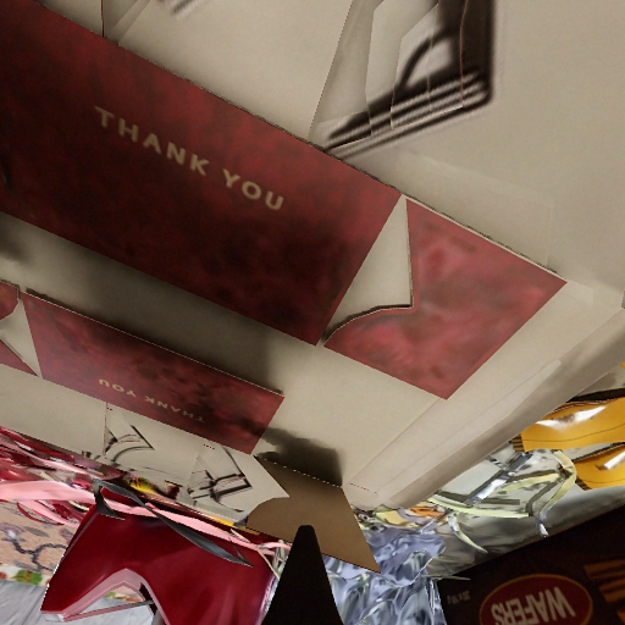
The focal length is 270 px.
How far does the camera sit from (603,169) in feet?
0.264

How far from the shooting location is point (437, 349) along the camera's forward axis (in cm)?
11.7

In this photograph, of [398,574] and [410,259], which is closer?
[410,259]

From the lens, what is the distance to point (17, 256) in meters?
0.123

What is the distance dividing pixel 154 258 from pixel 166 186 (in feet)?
0.096

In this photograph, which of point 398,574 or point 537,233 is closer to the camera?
point 537,233

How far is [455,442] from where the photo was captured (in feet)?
0.518

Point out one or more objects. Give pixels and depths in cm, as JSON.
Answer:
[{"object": "black ribbon", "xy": [184, 532], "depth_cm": 19.2}, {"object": "orange candy", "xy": [602, 464], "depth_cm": 15.6}]

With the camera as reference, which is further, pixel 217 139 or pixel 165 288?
pixel 165 288

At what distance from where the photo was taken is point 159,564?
22.9 centimetres

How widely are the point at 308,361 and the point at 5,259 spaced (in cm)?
14.8

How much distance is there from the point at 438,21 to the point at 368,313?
88 mm

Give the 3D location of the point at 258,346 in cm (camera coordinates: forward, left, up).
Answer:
(13.3, 2.7, -1.7)

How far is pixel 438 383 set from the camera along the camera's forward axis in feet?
0.412

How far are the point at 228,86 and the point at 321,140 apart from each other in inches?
1.30

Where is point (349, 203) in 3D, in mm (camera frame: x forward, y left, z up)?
(93, -13, 38)

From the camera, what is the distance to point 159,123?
0.087 m

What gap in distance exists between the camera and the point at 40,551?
0.352 m
